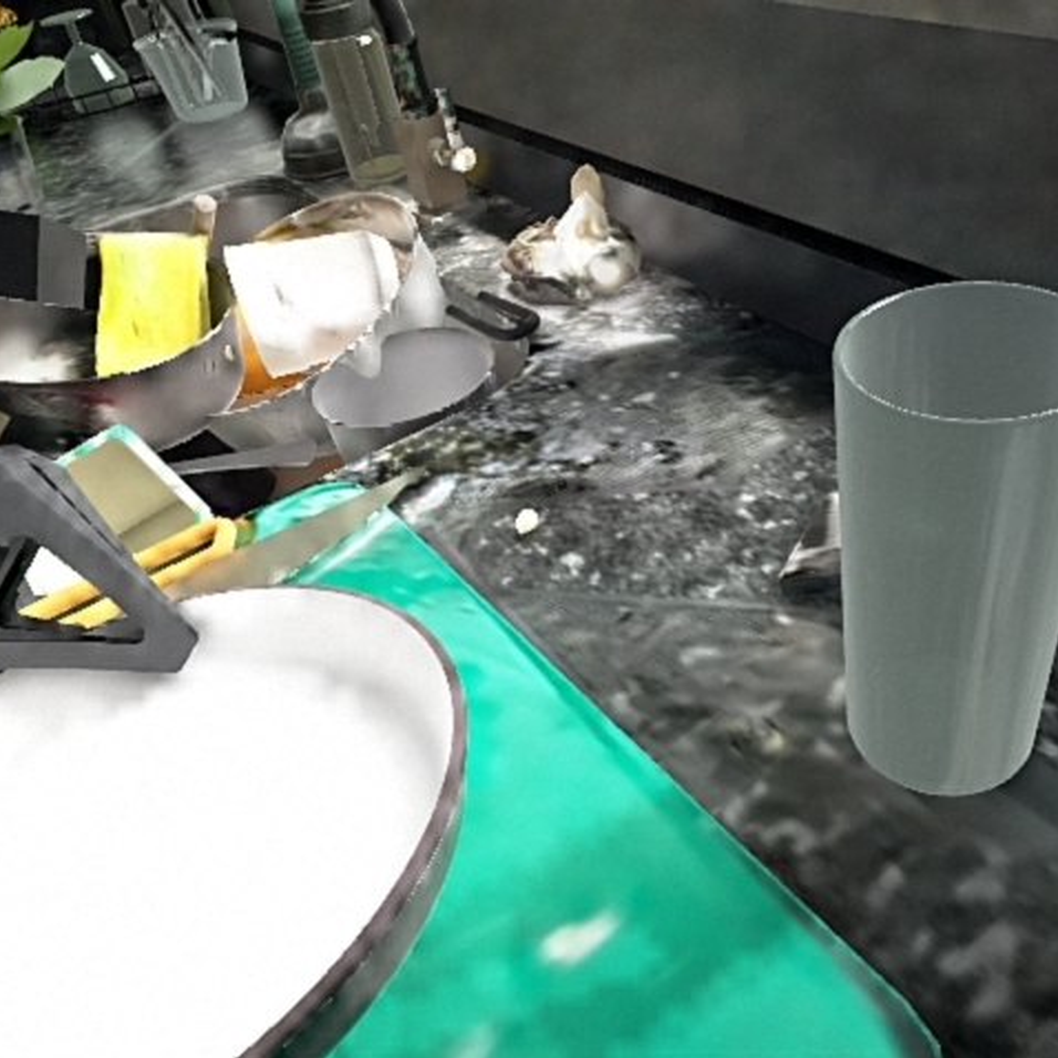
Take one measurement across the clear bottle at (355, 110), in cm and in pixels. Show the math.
Real span ≈ 5.5 cm
Edges: (332, 117), (395, 99)
Apparent span = sqrt((395 - 332)^2 + (117 - 99)^2) = 66 px
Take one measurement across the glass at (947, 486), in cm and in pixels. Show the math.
Real span ≈ 15.3 cm
Edges: (879, 772), (996, 283)
Apparent span = sqrt((996 - 879)^2 + (772 - 283)^2) = 503 px
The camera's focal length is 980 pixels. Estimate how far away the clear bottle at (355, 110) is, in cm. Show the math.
Depth = focal length * real span / apparent span = 980 * 5.5 / 66 = 81.7 cm
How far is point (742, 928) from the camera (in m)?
0.28
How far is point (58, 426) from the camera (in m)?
0.57
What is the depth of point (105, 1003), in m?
0.23
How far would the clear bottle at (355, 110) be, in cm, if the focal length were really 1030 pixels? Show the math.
Depth = focal length * real span / apparent span = 1030 * 5.5 / 66 = 85.8 cm
